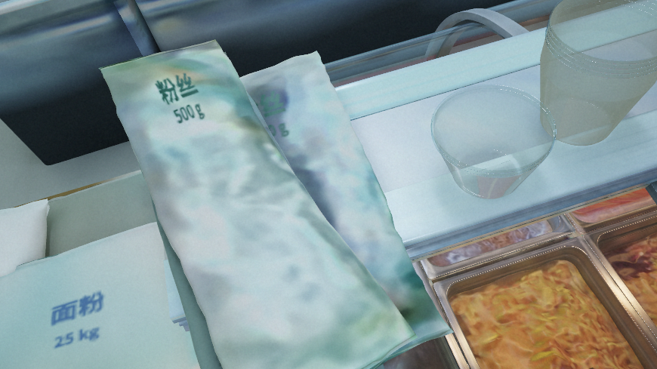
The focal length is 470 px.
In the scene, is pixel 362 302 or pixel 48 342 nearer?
pixel 362 302

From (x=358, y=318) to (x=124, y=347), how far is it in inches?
19.70

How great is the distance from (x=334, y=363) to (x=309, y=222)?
0.137 m

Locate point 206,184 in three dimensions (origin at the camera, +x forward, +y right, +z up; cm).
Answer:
(49.4, -12.7, -0.1)

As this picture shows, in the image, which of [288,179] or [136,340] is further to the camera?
[136,340]

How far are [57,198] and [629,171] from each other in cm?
118.6

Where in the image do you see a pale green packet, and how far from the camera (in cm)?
(240,275), 42.6 cm

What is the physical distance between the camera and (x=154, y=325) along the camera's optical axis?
0.748 meters

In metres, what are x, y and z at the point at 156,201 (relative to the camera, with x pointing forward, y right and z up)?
(0.490, -0.178, -0.018)

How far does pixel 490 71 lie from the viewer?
0.649 meters

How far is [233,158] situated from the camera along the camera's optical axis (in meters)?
0.516

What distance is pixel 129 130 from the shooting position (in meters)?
0.551

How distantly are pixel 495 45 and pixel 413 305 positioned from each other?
43.3 cm

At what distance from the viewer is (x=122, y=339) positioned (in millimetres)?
740

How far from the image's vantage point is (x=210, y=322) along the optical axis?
1.331 feet

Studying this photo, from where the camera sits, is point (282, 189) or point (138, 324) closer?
point (282, 189)

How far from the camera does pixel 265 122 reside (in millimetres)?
588

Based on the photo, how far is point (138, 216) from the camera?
39.96 inches
